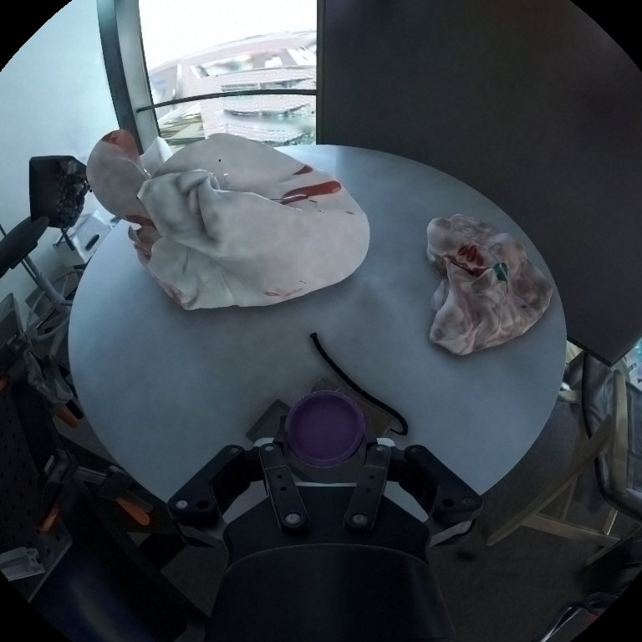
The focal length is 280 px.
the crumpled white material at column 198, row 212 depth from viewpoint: 18.1 cm.
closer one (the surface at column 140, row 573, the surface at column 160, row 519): The surface at column 140, row 573.
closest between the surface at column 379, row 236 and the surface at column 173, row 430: The surface at column 173, row 430.
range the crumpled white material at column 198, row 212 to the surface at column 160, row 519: 61.8 cm.
